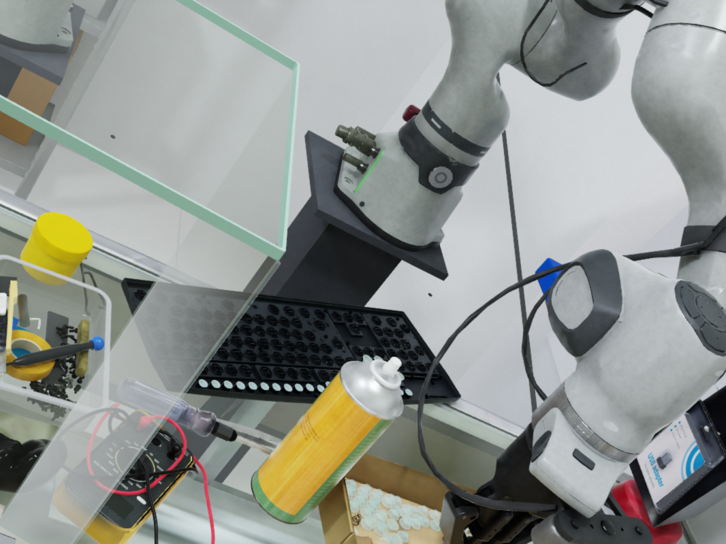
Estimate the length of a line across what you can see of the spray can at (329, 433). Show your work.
Real size: about 6.2 cm
Edges: (305, 411), (358, 459)
Size in pixels = sqrt((358 - 305)^2 + (459 - 411)^2) = 72 px
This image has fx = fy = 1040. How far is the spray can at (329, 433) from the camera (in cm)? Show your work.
Depth = focal length * real size / size in pixels = 1040 * 6.2 / 72 = 89.6 cm
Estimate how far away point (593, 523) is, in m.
0.867
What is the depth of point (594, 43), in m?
1.297
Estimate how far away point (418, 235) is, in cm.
149.2
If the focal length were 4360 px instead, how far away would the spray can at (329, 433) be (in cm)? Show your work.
Depth = focal length * real size / size in pixels = 4360 * 6.2 / 72 = 375.4 cm
